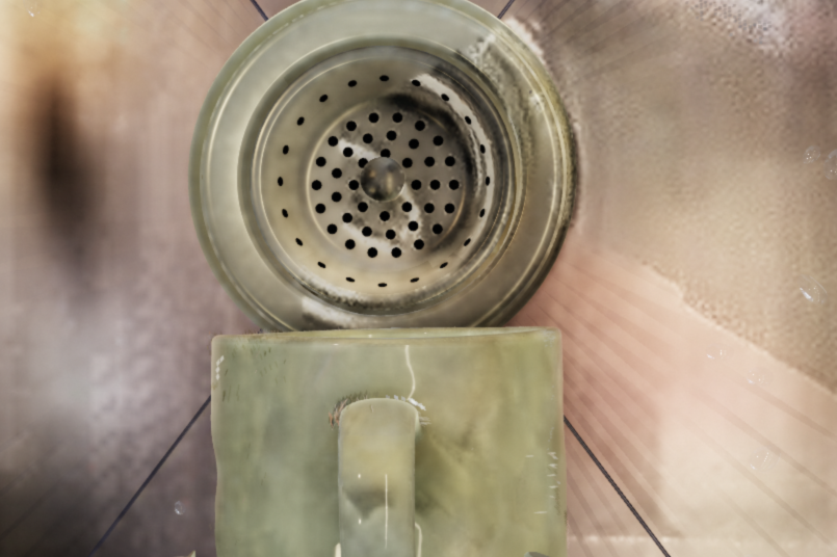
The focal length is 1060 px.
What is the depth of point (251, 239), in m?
0.32
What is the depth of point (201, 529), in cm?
31.3
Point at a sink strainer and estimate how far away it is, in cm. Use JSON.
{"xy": [395, 154], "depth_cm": 33.9}
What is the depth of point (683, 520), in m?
0.30
